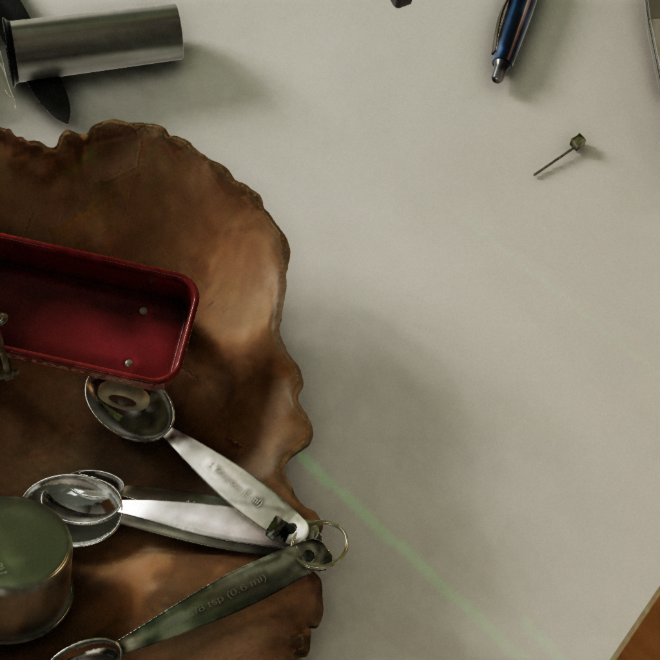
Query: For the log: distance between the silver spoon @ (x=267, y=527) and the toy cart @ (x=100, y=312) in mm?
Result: 121 mm
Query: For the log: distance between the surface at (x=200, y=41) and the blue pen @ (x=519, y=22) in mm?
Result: 155 mm
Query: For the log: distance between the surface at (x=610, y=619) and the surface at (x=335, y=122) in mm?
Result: 270 mm
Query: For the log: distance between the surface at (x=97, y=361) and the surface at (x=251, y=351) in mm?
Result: 64 mm
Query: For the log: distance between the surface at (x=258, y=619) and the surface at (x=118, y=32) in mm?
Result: 303 mm
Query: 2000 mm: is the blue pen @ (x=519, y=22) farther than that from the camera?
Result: no
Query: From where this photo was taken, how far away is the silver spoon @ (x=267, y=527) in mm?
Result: 680 mm
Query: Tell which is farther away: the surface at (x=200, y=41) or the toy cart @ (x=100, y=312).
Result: the surface at (x=200, y=41)
